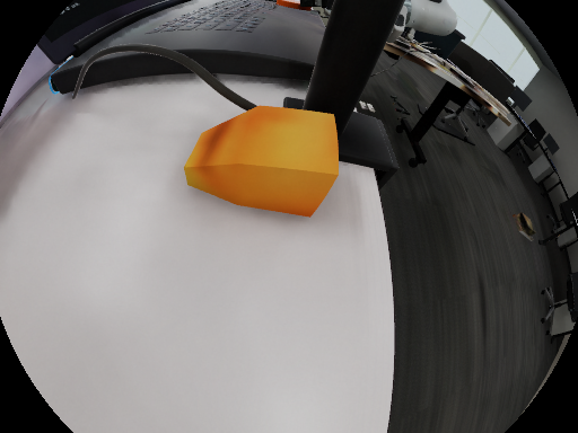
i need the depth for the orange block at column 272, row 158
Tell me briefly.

Close to 0.062 meters.

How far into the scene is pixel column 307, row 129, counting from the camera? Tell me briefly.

The camera is 0.070 meters from pixel column 307, row 129.

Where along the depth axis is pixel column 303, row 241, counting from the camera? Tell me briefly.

The depth is 0.080 meters.

